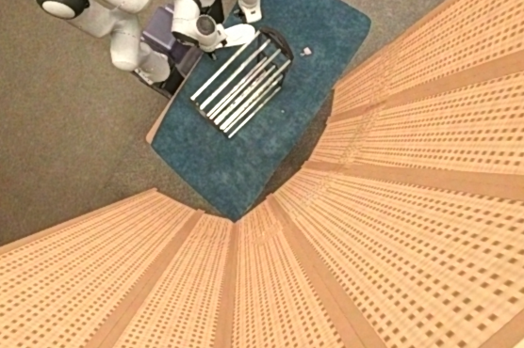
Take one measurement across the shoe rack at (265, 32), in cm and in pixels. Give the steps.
Actual size ≈ 41.9 cm
Edges: (208, 121), (286, 42)
Size in the image = √((286 - 208)² + (121 - 42)²) = 111 px
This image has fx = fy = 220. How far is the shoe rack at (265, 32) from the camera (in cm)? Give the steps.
Depth = focal length × actual size / size in the image = 220 × 41.9 / 111 = 83.0 cm
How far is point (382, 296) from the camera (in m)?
0.477
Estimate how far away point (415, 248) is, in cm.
51.1
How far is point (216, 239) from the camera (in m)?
1.479
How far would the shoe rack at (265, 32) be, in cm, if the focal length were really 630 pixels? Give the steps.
Depth = focal length × actual size / size in the image = 630 × 41.9 / 111 = 237.8 cm
